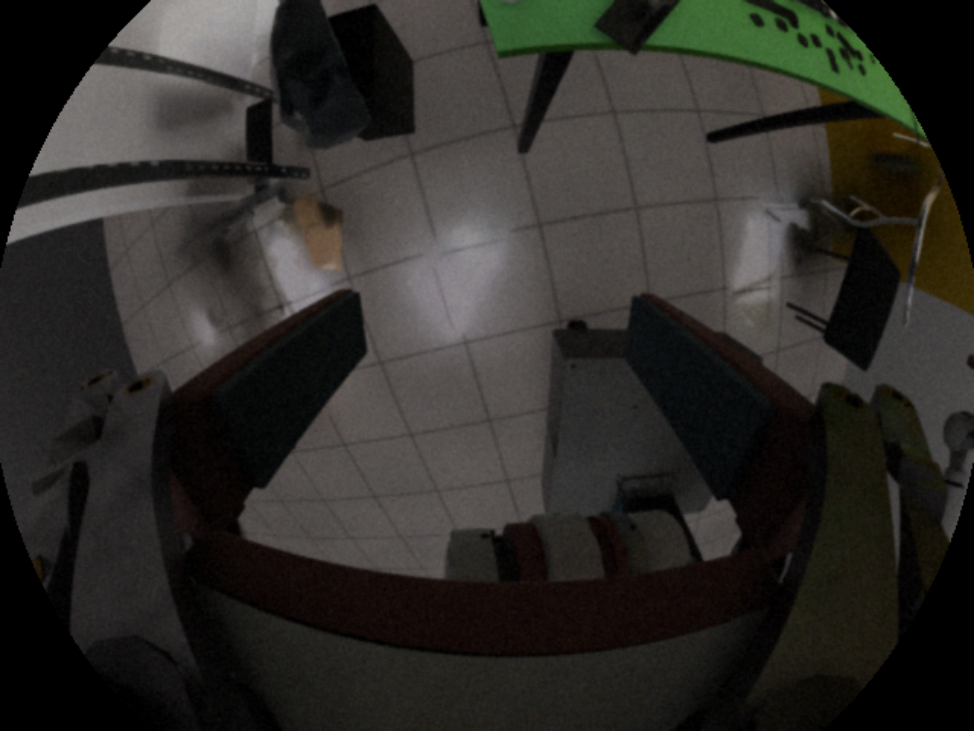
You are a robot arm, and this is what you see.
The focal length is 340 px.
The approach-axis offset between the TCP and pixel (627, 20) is 6.5 inches.
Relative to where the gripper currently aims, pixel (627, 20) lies 4.2 inches right and 8.4 inches up.
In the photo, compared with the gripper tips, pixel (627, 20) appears higher.
